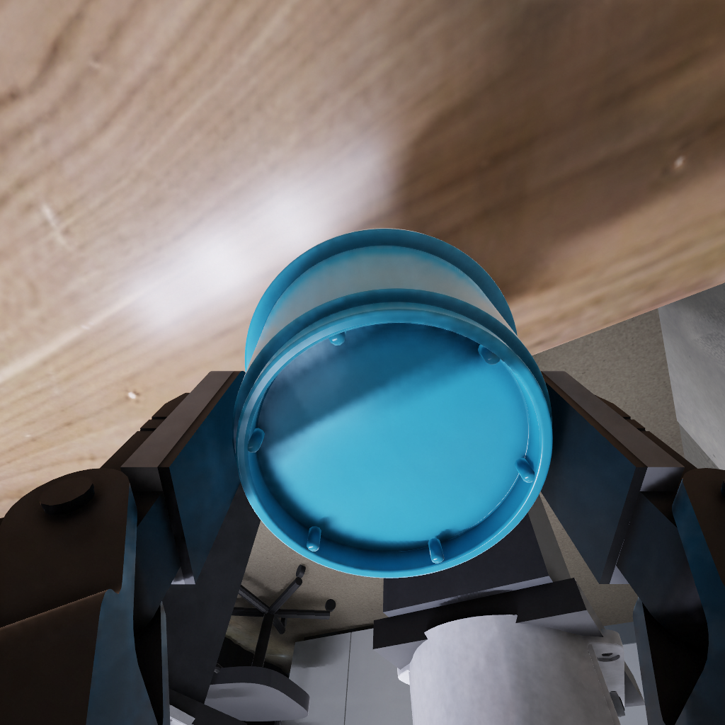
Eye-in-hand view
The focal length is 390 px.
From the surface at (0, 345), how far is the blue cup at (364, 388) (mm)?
217
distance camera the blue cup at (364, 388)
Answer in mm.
68
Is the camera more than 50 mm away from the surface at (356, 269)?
Yes.
